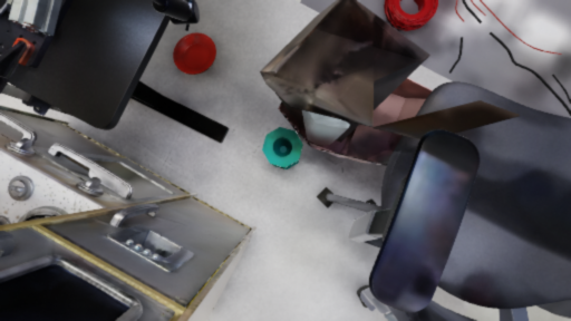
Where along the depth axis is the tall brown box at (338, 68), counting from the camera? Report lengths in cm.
65.1 cm.
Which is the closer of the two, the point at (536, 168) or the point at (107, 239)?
The point at (107, 239).
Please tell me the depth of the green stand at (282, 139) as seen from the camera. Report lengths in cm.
101.8 cm.
